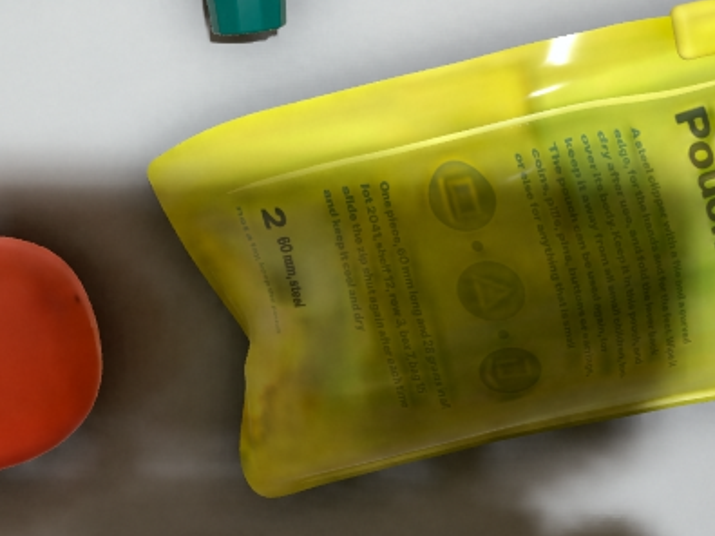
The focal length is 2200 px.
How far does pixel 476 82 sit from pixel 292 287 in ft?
0.135

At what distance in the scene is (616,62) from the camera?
33.0 centimetres

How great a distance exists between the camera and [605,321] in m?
0.328

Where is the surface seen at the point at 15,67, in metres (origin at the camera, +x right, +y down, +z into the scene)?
(-0.053, -0.031, 0.337)

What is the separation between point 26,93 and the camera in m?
0.338

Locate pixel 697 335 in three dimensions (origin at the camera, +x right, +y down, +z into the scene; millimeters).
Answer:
(50, 10, 333)

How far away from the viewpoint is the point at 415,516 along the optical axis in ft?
1.178

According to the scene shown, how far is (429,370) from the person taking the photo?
12.93 inches

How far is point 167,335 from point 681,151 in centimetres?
8.5

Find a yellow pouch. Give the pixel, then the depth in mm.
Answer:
(667, 154), 329 mm

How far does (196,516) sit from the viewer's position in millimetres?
357

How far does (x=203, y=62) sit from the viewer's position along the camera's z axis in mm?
338

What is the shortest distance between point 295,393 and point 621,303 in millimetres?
50

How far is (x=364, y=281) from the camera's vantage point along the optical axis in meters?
0.328
